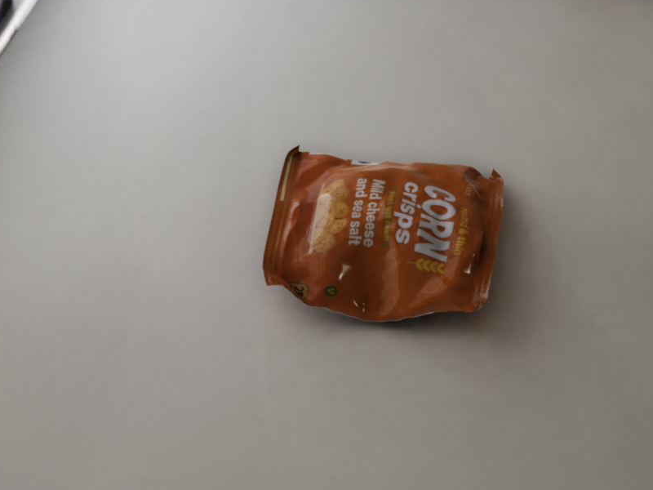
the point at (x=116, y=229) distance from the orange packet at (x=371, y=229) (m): 0.18
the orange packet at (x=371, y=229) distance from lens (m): 1.23
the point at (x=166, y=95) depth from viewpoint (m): 1.38
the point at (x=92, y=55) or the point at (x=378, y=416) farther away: point at (x=92, y=55)
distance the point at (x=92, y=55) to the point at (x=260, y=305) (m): 0.28
